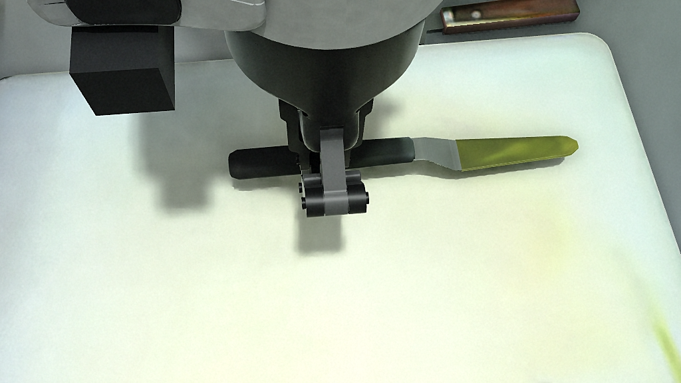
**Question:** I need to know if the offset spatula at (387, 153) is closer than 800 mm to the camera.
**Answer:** yes

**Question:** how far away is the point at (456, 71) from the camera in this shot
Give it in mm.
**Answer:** approx. 428 mm

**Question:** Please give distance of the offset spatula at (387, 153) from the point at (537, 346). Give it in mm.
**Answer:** approx. 134 mm

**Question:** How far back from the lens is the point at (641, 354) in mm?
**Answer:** approx. 364 mm

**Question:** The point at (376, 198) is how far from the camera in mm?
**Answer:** approx. 389 mm

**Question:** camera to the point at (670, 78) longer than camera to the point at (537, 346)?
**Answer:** yes

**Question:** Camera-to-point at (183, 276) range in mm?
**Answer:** approx. 363 mm

